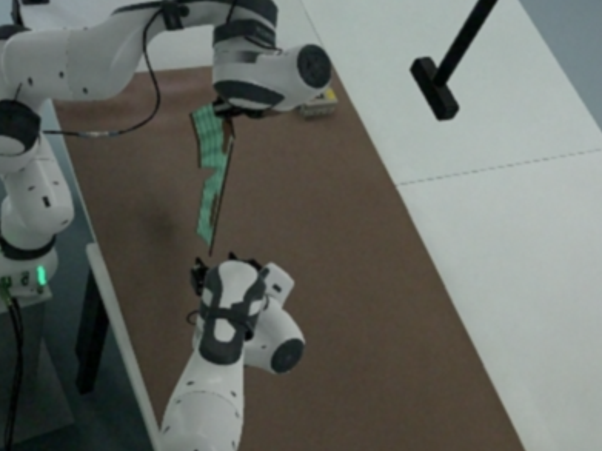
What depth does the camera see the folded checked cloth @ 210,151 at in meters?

That's 1.91 m.

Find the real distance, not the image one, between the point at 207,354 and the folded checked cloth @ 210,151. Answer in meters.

Approximately 0.75 m.

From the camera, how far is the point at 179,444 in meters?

Depth: 1.13 m.

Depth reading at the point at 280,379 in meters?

Close to 1.93 m.

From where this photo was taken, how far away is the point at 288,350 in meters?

It's about 1.44 m away.

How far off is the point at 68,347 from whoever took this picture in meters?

It's 2.63 m away.

